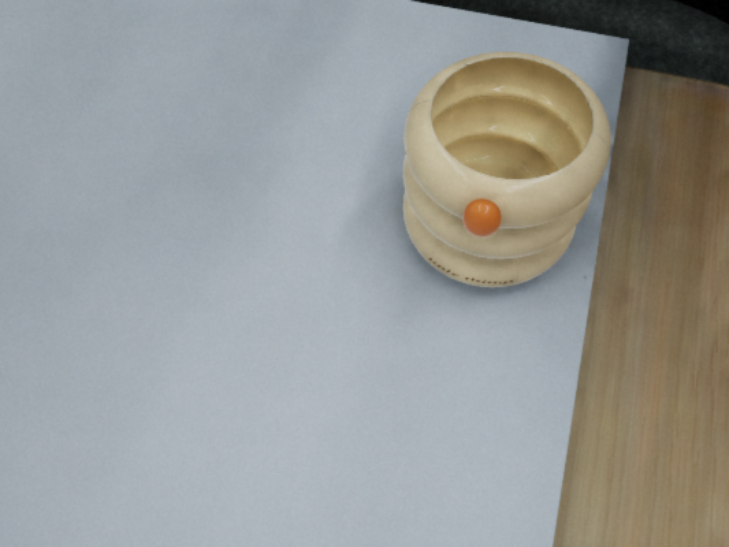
the cream stacked ring pen holder seen at (521, 127) to point (293, 494) straight line: 248mm
the cream stacked ring pen holder seen at (521, 127) depth (from camera): 428mm
point (654, 86) depth: 514mm
measured depth of point (293, 494): 365mm
closer to camera (point (487, 111) vs point (562, 197)): point (562, 197)
point (699, 348) depth value: 418mm
dist point (654, 86) to point (487, 111): 165mm
point (237, 326) camera distance: 410mm
